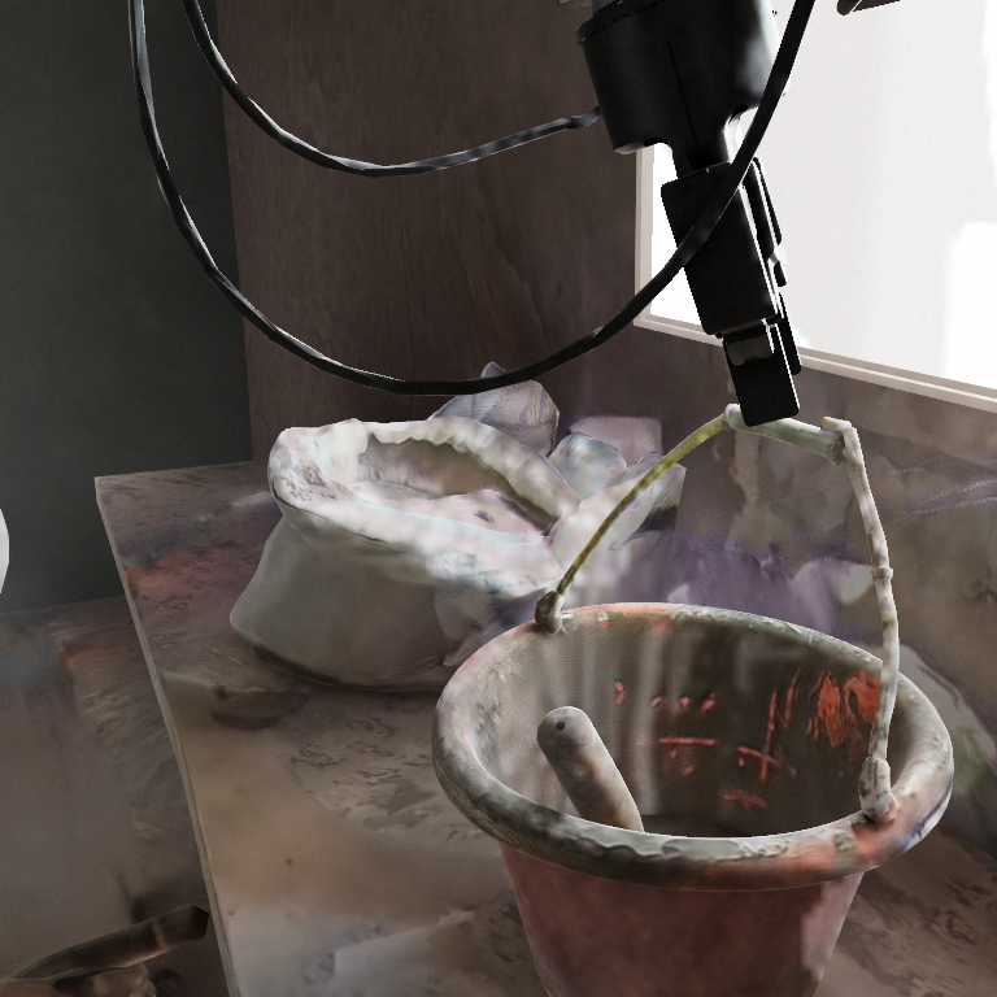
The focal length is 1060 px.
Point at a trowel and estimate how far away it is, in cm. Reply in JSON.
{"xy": [554, 732], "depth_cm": 52.4}
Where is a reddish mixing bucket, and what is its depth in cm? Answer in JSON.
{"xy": [738, 784], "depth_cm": 76.1}
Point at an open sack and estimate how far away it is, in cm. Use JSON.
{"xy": [365, 567], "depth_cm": 93.2}
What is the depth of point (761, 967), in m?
0.58
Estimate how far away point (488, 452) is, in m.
1.11
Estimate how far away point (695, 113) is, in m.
0.40
